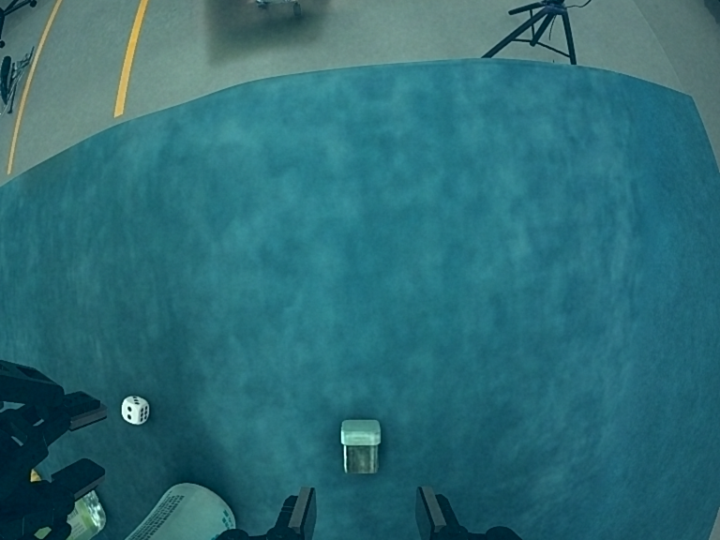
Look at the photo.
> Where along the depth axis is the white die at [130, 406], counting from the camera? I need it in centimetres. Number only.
20.9
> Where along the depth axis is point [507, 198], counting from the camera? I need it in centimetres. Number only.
24.2
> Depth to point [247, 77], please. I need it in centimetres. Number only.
103.6
